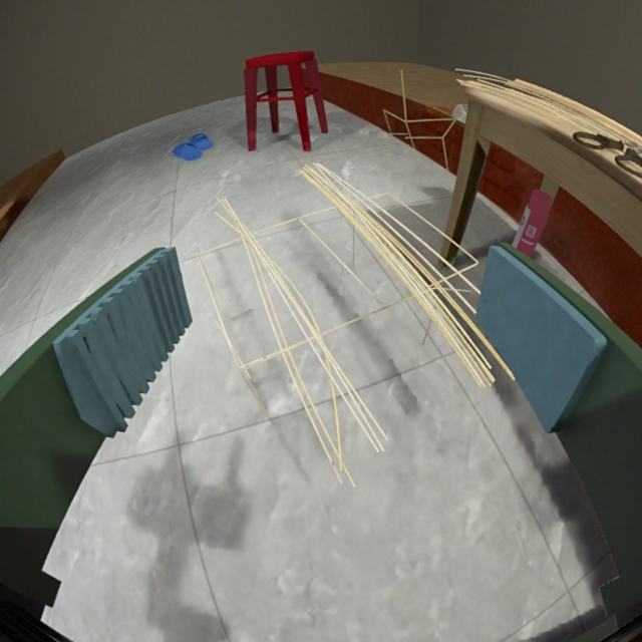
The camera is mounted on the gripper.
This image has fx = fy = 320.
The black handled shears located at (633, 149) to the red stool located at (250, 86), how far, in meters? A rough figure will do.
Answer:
1.35
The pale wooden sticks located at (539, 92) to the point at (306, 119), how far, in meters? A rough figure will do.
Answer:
0.95
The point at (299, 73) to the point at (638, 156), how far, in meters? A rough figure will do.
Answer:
1.20
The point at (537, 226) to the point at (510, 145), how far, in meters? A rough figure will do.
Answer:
0.34
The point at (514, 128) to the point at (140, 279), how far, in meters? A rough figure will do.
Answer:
0.56
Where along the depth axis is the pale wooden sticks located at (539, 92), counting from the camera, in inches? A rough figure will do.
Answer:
17
